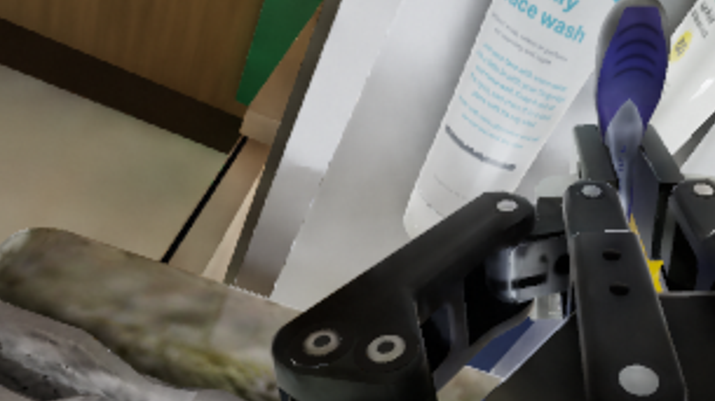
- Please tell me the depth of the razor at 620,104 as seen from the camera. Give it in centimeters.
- About 13.2 cm.
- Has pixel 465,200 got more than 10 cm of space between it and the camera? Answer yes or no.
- yes
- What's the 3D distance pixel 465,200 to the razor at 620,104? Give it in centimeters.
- I'd say 10.6 cm.
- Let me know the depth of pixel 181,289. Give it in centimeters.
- Approximately 20.6 cm.
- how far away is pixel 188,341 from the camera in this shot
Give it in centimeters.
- Close to 19.4 cm.
